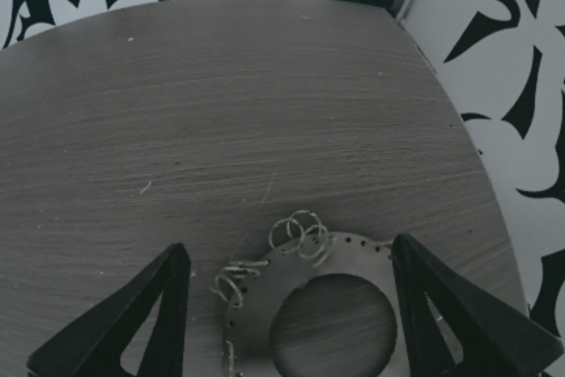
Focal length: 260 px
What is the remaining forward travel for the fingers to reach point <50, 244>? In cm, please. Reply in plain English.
Approximately 1.4 centimetres.
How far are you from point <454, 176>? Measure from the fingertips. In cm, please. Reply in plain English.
My estimate: 20.1 centimetres.
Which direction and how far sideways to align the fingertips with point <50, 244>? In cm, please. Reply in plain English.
Should be 18.8 centimetres to the left.
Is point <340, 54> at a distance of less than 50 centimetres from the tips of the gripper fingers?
Yes.
